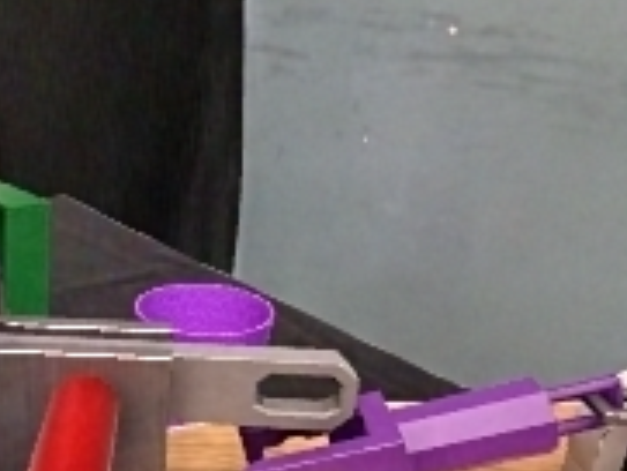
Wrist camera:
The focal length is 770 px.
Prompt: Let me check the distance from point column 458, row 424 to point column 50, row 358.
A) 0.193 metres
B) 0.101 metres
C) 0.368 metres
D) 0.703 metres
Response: B

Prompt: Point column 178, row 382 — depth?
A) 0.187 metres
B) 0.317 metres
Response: A

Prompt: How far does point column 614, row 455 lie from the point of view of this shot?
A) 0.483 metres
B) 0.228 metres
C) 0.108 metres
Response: B

